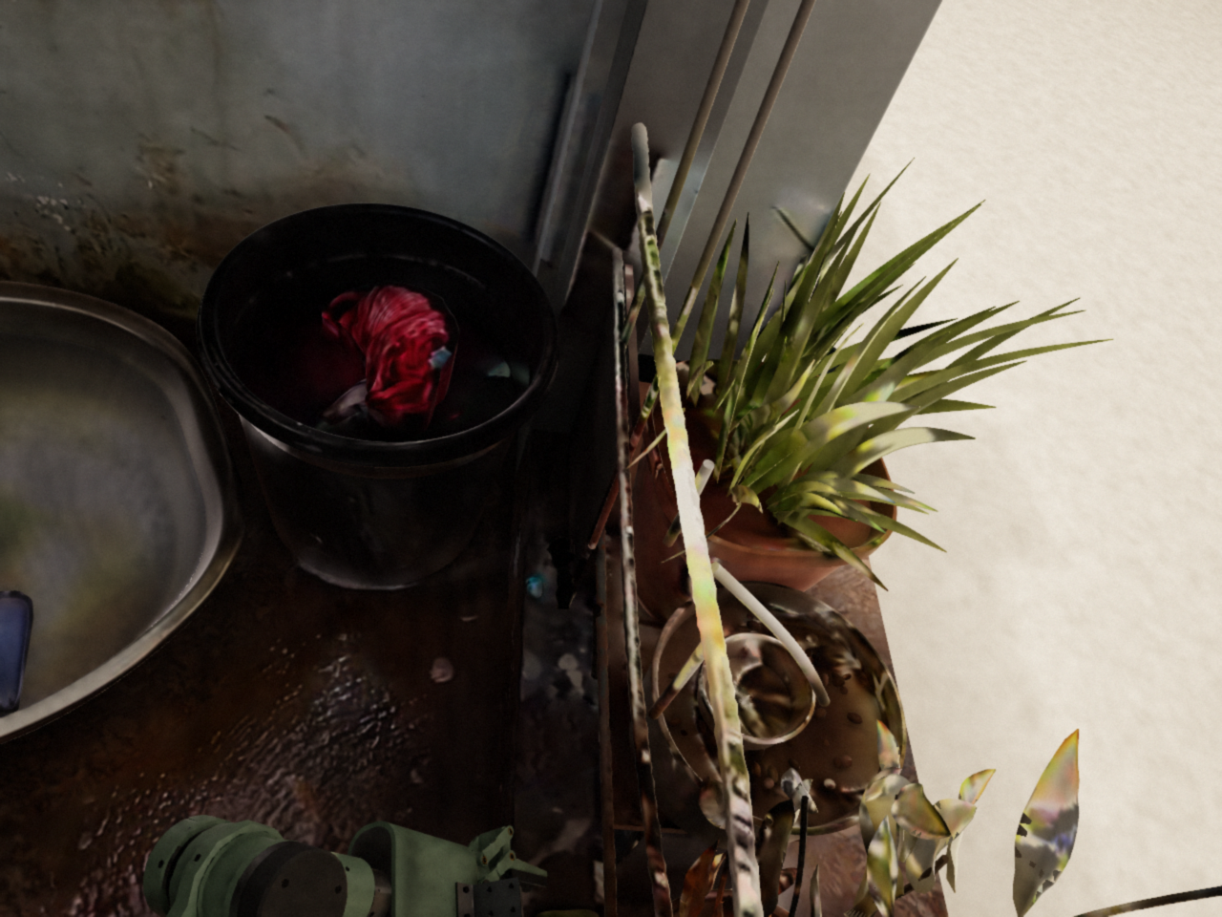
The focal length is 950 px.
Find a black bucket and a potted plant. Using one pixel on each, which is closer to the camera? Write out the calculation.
Black bucket: pixel (502, 357), depth ≈ 109.0 cm
Potted plant: pixel (916, 833), depth ≈ 45.4 cm
Comparison: 45.4 < 109.0
Closer to the camera: potted plant
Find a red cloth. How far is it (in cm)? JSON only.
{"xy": [405, 387], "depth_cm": 94.6}
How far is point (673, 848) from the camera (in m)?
0.814
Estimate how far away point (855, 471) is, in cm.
70.5
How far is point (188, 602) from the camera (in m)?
0.872
